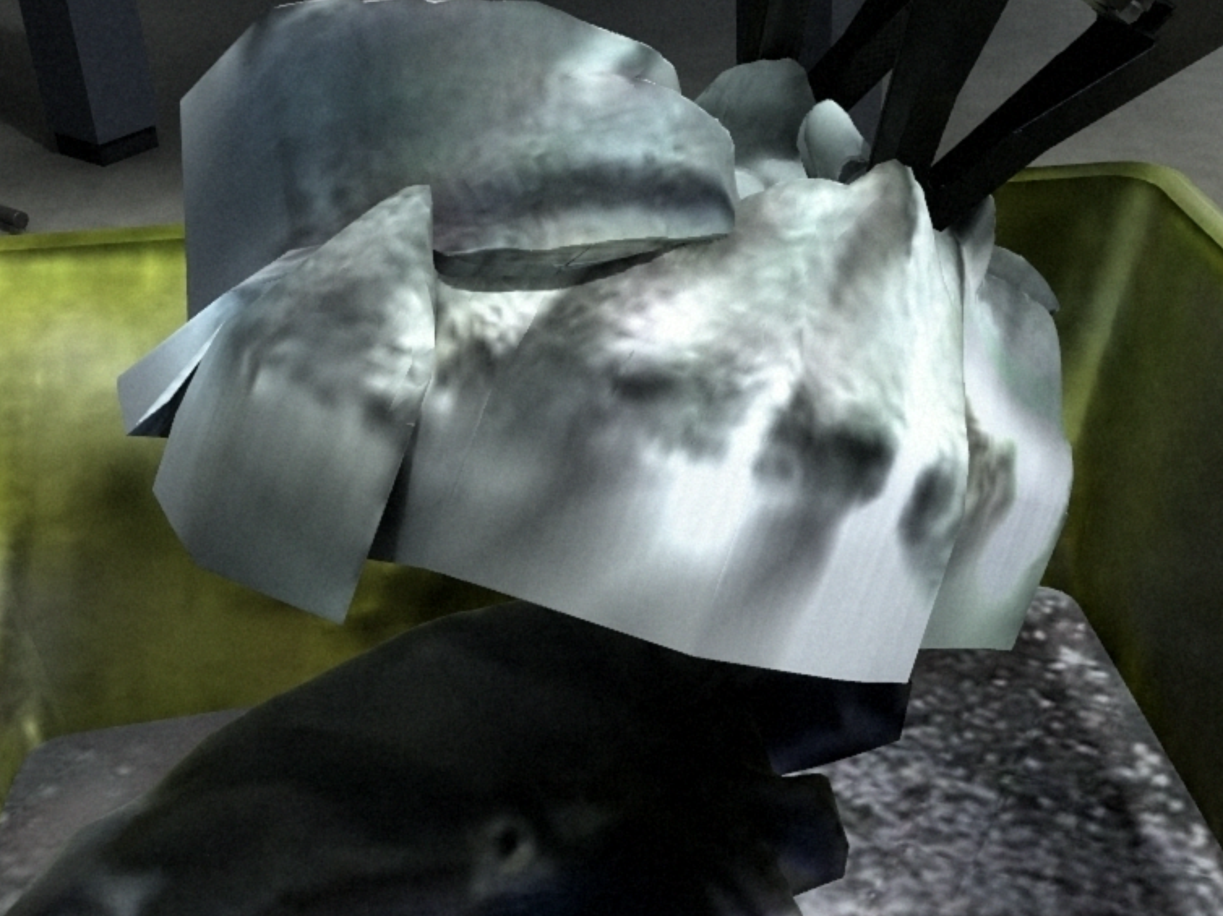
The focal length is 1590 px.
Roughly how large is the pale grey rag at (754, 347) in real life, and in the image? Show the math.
Physical size ~ 17.7 cm
Opposite edges: (186, 284), (1062, 382)
Apparent size = sqrt((1062 - 186)**2 + (382 - 284)**2) = 881 px
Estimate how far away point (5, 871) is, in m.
0.408
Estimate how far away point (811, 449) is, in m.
0.275
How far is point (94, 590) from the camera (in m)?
0.441
